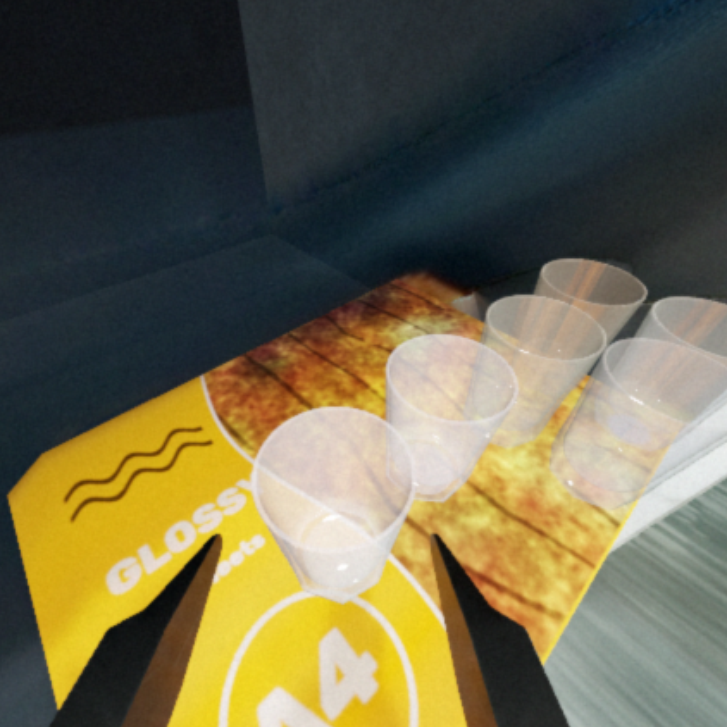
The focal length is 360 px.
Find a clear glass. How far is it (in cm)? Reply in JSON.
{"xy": [314, 483], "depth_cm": 15.3}
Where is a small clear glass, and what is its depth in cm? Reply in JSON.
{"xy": [433, 405], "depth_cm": 18.5}
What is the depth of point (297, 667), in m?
0.131
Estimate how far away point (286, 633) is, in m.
0.139
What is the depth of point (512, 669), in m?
0.069
